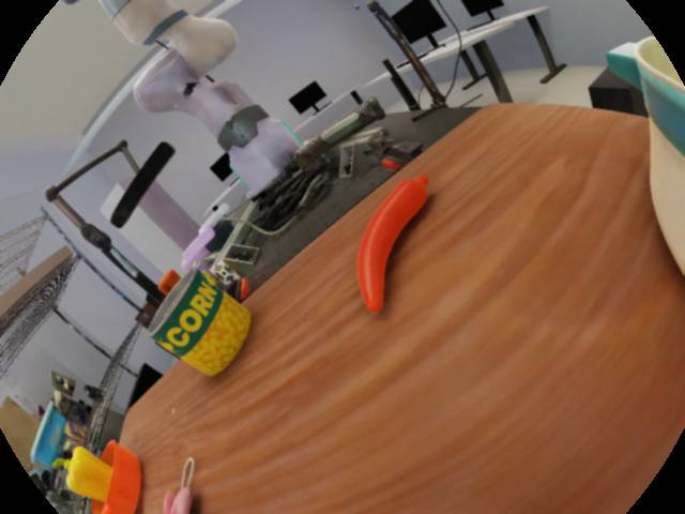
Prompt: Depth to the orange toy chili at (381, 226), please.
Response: 13.6 centimetres

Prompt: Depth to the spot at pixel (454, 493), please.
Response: 4.8 centimetres

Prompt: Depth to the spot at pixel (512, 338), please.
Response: 7.1 centimetres

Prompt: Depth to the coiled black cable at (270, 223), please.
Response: 43.2 centimetres

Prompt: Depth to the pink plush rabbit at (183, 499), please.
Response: 7.9 centimetres

